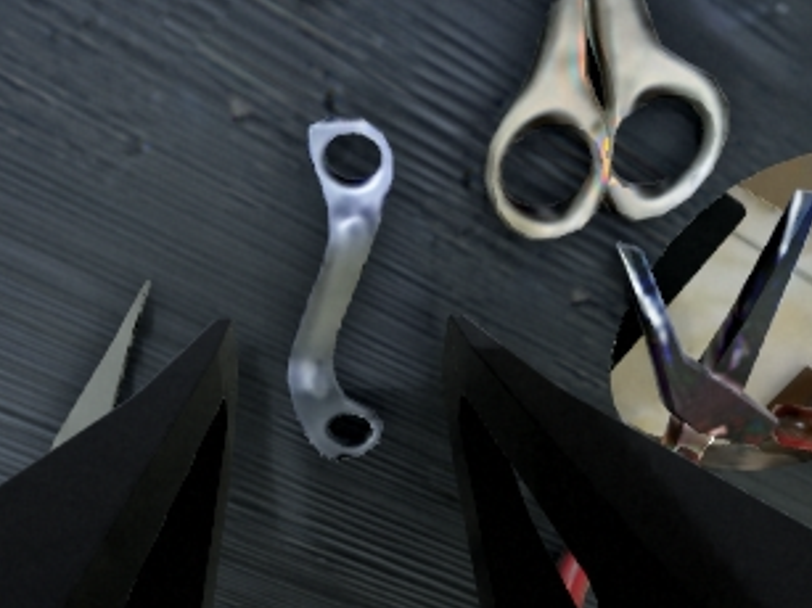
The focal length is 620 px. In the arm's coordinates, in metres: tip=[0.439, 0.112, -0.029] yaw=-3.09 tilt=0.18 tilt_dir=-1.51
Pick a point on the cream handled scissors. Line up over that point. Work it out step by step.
Cream handled scissors: at (644, 72)
Going straight down, the gripper lands at: (338, 310)
Error right in the image: about 0.055 m
Error up in the image: about 0.047 m
Image right, in the arm's axes = (cos(yaw), sin(yaw)) = (cos(-3.09), sin(-3.09)) = (-0.999, -0.052)
Image up, in the arm's axes = (-sin(yaw), cos(yaw)) = (0.052, -0.999)
Move = error right * image right + error up * image up = 0.055 * (-0.999, -0.052) + 0.047 * (0.052, -0.999) = (-0.053, -0.050) m
New position = tip + move = (0.439, 0.112) + (-0.053, -0.050) = (0.386, 0.062) m
Length of the move = sqrt((-0.053)^2 + (-0.050)^2) = 0.073 m
Already lined up (within 0.02 m)? 0.073 >= 0.02, so no
